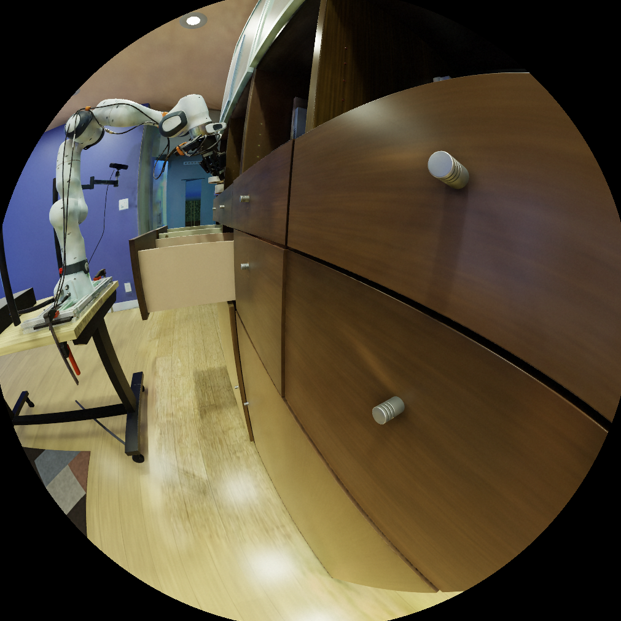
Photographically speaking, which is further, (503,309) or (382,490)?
(382,490)

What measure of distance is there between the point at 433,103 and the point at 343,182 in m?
0.082

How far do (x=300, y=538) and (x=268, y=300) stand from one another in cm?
89.5

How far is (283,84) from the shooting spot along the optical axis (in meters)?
0.368

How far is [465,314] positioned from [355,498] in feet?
0.741

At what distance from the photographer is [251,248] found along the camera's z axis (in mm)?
357

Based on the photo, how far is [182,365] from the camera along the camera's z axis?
1.369m

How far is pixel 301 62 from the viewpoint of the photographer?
295 mm

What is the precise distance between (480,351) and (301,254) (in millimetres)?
172

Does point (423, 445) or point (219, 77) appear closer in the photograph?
point (423, 445)

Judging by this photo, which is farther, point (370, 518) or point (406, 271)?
point (370, 518)

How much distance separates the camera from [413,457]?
10.8 centimetres

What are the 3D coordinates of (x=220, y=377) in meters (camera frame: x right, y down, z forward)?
(-0.590, 0.440, 1.329)

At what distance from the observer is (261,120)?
40.2 centimetres

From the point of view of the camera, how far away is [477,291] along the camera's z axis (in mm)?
72

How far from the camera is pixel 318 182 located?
15.9cm

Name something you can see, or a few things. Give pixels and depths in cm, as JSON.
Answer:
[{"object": "cabinet door", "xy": [237, 374], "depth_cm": 72.5}, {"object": "drawer", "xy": [260, 316], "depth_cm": 35.6}, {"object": "glass door", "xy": [254, 64], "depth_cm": 30.0}]

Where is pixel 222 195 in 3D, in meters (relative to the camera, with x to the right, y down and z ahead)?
(-0.320, -0.414, 0.681)
